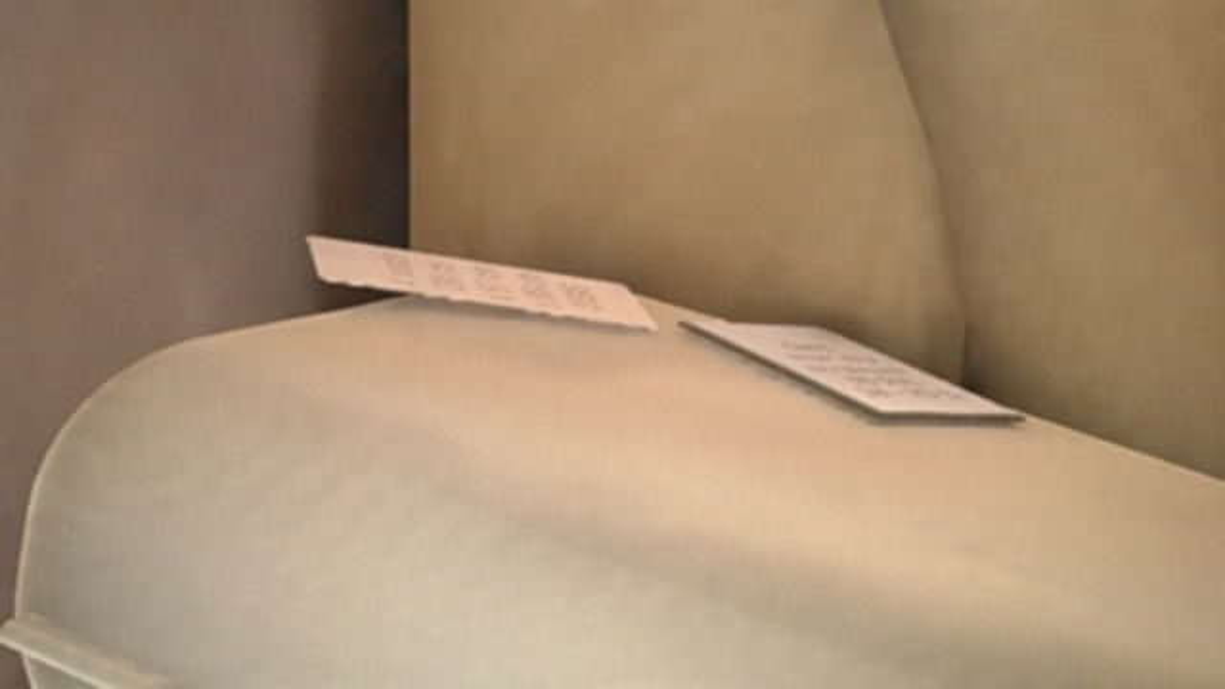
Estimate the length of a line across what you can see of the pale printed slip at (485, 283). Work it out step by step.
True size: about 9.5 cm
Edges: (312, 257), (643, 308)
Size in pixels = sqrt((643 - 312)^2 + (308 - 257)^2) = 335 px
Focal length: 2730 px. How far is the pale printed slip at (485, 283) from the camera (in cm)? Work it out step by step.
Depth = focal length * true size / size in pixels = 2730 * 9.5 / 335 = 77.4 cm
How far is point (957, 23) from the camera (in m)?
0.729
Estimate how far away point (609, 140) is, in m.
0.818
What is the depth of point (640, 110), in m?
0.808
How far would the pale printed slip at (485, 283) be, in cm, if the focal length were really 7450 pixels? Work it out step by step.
Depth = focal length * true size / size in pixels = 7450 * 9.5 / 335 = 211.3 cm
